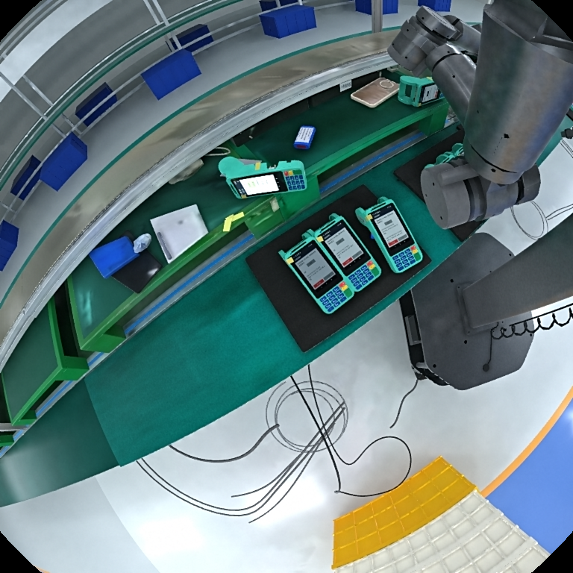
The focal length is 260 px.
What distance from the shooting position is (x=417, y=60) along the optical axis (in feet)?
0.825

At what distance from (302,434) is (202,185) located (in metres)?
1.130

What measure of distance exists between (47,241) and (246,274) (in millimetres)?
633

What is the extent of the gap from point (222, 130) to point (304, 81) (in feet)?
0.775

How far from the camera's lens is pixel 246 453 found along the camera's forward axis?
110.1 cm

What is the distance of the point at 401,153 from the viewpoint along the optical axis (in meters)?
0.615

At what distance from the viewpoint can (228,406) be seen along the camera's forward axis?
52.2cm

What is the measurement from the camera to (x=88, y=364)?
0.619 m

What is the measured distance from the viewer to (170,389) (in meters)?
0.555

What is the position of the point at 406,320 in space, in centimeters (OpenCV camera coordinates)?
(46.8, 13.3, 93.7)

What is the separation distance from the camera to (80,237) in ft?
1.629

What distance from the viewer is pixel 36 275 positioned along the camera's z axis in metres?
0.508

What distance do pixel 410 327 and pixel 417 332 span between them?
0.069 m

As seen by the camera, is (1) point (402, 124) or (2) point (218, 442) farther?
(2) point (218, 442)

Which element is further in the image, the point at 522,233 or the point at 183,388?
the point at 522,233

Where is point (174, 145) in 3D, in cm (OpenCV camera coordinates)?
(-25.9, -32.5, 50.0)

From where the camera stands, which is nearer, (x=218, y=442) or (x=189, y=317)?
(x=189, y=317)

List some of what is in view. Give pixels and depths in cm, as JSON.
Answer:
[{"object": "teal payment terminal", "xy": [427, 87], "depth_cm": 46.5}, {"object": "flat white rectangular slab", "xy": [186, 221], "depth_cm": 53.2}]
